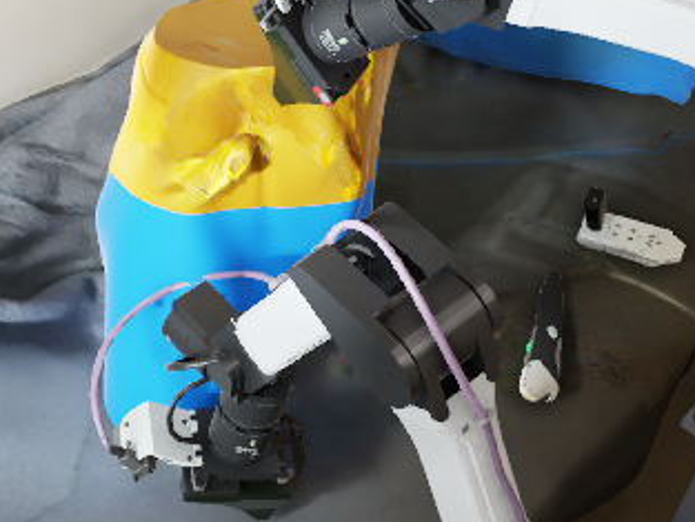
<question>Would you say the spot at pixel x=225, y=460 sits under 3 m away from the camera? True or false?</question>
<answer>True</answer>
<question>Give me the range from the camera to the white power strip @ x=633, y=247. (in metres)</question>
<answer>1.62</answer>
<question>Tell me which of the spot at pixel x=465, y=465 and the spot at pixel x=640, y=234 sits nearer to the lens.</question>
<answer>spot at pixel x=465, y=465</answer>
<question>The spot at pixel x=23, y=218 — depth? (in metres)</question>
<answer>1.52</answer>
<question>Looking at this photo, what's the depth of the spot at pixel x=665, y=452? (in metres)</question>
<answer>2.04</answer>
